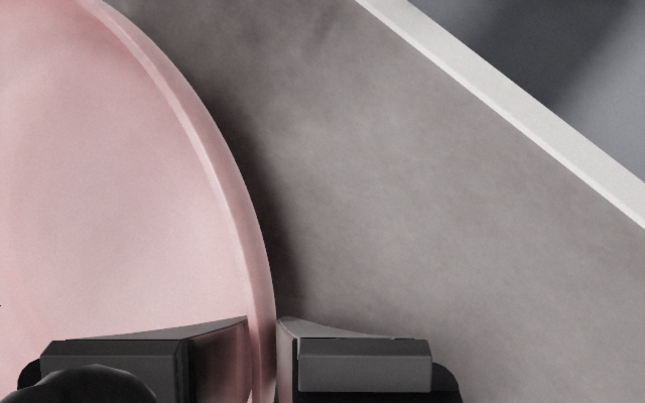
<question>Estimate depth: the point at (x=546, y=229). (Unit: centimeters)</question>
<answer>approx. 18.3 cm</answer>
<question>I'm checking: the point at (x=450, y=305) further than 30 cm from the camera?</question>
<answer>no</answer>
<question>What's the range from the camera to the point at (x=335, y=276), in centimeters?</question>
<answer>approx. 22.2 cm</answer>
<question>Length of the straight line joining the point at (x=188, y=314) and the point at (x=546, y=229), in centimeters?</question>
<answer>approx. 11.6 cm</answer>
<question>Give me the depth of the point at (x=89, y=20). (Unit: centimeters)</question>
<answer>approx. 22.6 cm</answer>
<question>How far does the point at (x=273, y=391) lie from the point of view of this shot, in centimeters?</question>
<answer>approx. 19.8 cm</answer>
